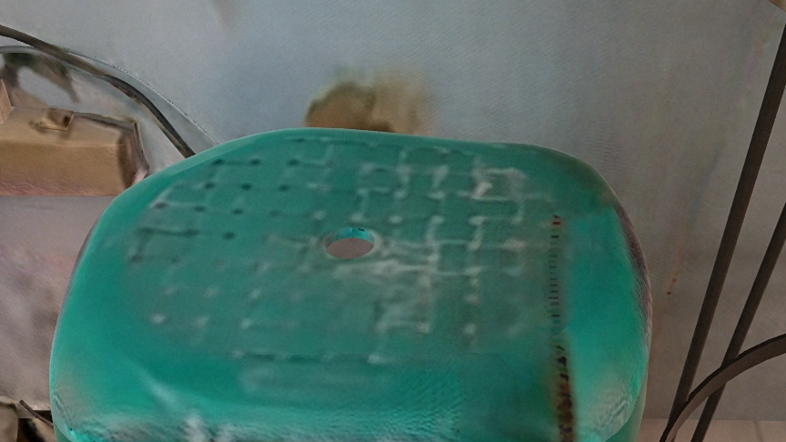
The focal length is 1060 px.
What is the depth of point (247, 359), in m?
0.543
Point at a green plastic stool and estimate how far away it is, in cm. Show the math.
Location: (166, 396)
Edges: (52, 342), (651, 342)
Size in pixels = 651 - 52 = 599 px
Actual size ≈ 31.9 cm
Depth = focal length × actual size / size in pixels = 1060 × 31.9 / 599 = 56.5 cm
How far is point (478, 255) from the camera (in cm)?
60.3
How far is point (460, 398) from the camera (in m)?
0.531
